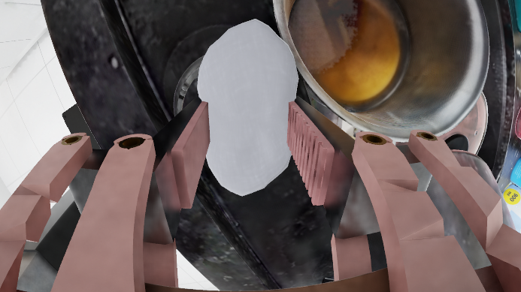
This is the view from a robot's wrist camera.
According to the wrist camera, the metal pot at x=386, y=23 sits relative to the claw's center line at 0.065 meters up.
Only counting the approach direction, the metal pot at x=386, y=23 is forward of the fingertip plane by 0.092 meters.
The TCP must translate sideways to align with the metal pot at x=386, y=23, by 0.139 meters to the right.
